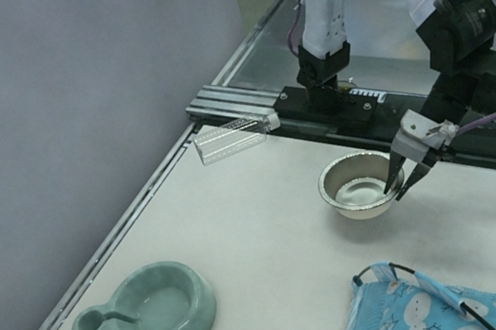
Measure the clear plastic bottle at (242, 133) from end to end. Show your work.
Actual size ≈ 14.9 cm
Edge pixels: (197, 152), (270, 122)
Size in the image = sqrt((270 - 197)^2 + (152 - 122)^2) = 79 px
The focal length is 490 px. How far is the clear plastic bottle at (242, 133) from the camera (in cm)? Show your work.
Distance = focal length * actual size / size in the image = 490 * 14.9 / 79 = 92.4 cm
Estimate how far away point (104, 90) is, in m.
0.857
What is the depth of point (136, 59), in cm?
91.1
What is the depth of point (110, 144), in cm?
89.6
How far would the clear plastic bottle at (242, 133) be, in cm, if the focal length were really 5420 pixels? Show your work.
Distance = focal length * actual size / size in the image = 5420 * 14.9 / 79 = 1022.3 cm
